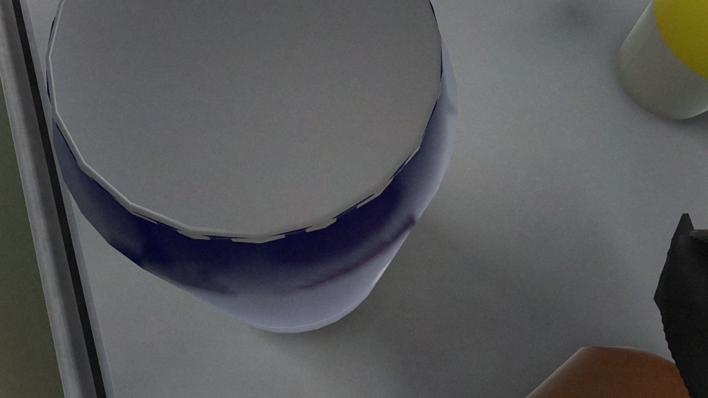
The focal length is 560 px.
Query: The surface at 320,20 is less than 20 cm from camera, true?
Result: yes
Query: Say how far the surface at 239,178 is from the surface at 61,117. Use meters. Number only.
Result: 0.025
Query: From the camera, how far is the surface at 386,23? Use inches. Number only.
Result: 3.1
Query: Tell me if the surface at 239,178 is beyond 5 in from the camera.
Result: no
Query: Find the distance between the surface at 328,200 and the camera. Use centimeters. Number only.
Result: 7.1
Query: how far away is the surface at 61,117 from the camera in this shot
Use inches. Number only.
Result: 2.9
